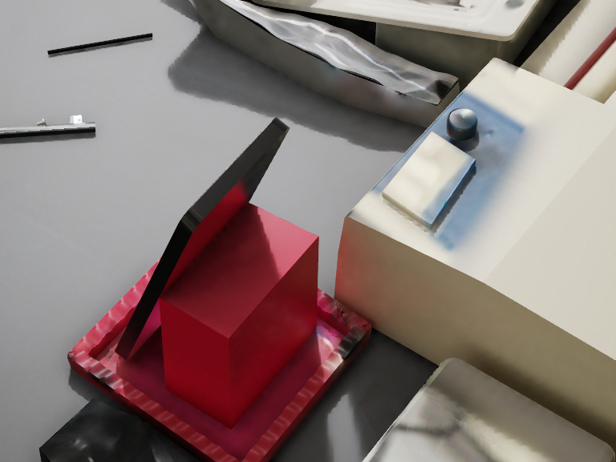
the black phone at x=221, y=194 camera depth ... 97.8 cm
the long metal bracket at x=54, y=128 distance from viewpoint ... 120.6 cm
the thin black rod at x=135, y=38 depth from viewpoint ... 124.8 cm
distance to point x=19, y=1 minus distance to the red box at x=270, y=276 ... 22.6 cm
